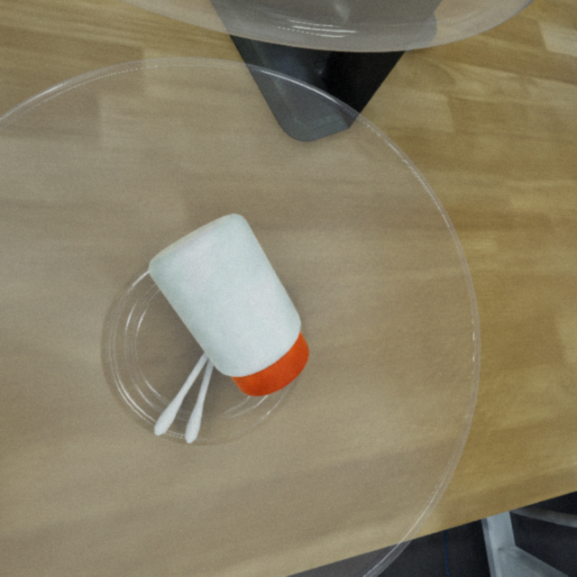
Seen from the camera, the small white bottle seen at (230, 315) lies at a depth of four inches.
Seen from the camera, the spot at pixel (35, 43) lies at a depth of six inches.
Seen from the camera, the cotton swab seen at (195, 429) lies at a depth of five inches.
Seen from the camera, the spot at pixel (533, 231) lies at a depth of eight inches.
